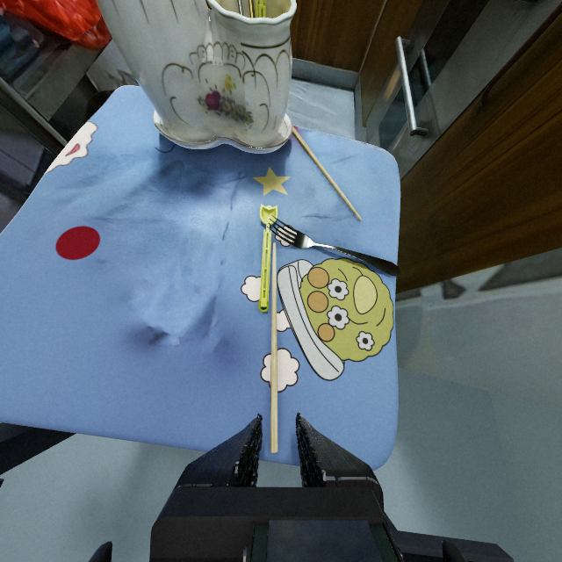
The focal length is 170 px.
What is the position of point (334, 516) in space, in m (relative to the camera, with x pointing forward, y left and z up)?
(0.051, -0.016, -0.071)

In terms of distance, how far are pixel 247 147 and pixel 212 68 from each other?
0.075 meters

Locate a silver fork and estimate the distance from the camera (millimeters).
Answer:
[305, 240], 229 millimeters

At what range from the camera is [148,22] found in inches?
5.57

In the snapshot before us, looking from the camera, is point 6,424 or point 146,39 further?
point 6,424

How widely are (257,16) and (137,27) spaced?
4.79 inches

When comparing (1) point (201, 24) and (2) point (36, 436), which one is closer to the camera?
(1) point (201, 24)

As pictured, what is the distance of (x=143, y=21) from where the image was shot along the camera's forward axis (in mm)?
141

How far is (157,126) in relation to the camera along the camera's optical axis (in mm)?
232

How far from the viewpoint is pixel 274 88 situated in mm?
191

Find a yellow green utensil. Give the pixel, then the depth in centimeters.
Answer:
(265, 284), 20.4 centimeters

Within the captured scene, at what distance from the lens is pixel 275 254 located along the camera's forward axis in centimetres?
21.4

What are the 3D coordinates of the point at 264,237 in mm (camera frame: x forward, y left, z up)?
(218, 21, 55)

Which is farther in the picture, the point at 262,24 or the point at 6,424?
the point at 6,424

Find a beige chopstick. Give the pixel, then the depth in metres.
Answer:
(274, 357), 0.178 metres

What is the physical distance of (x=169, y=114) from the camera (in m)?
0.205

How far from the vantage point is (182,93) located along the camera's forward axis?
18.5 cm

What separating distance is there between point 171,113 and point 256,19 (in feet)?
0.412

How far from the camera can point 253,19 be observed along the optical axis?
0.147 m

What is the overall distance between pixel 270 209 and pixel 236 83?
0.425ft
